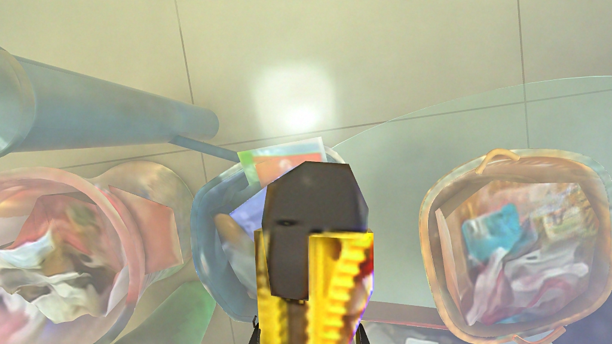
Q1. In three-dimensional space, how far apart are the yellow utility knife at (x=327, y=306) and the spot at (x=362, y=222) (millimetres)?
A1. My estimate is 28 millimetres.

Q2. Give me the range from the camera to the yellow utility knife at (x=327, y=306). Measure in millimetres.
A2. It's 101 millimetres away.

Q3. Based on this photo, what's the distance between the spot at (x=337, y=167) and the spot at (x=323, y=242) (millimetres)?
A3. Roughly 23 millimetres in a straight line.

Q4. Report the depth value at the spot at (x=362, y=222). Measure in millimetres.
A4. I'd say 95 millimetres.

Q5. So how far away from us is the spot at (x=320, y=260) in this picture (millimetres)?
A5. About 100 millimetres from the camera.

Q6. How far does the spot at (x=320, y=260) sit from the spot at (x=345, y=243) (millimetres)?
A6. Best guess: 9 millimetres.

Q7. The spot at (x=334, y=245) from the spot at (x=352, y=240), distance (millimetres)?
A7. Estimated: 6 millimetres.

